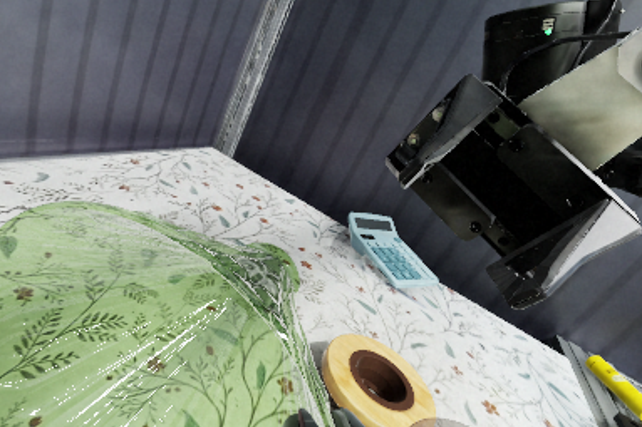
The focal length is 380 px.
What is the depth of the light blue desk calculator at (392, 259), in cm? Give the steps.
Actual size ~ 14.9 cm
Endpoints: (355, 212), (414, 287)
Apparent size = sqrt((414 - 355)**2 + (287 - 212)**2) = 95 px
Distance = focal length * actual size / apparent size = 380 * 14.9 / 95 = 59.6 cm
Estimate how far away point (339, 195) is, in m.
0.77
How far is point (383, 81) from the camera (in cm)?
68.1
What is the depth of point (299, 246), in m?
0.54
